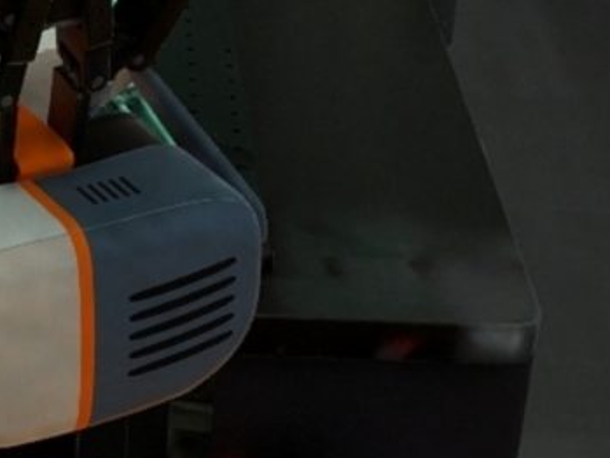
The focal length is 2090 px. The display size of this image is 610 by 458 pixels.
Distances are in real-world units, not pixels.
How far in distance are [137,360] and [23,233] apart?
0.255 ft

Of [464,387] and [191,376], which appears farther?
[464,387]

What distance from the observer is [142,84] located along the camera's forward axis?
97.0cm

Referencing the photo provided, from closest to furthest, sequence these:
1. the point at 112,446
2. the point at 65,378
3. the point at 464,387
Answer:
the point at 65,378 < the point at 464,387 < the point at 112,446

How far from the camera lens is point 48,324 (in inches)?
32.47

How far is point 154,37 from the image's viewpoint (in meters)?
0.850

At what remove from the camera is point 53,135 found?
2.860 ft

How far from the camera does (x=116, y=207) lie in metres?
0.841

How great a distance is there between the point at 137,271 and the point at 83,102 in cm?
7.5

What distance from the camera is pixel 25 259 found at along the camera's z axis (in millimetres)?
813

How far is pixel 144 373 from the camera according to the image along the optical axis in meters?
0.864

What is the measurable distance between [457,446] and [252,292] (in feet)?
1.174

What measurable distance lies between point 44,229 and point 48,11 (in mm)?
86

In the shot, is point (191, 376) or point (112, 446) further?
point (112, 446)

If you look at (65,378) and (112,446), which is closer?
(65,378)

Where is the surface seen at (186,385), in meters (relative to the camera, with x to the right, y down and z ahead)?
(-0.051, 0.067, 0.887)

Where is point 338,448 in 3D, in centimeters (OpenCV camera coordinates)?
(1.9, 12.8, 121.6)

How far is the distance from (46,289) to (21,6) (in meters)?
0.111

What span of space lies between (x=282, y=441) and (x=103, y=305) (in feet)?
1.293

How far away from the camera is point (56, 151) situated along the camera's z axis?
33.98 inches

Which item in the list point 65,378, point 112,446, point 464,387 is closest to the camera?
point 65,378

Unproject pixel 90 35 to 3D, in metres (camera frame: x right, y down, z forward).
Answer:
(-0.085, -0.076, 0.824)

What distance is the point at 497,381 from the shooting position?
120.0 centimetres
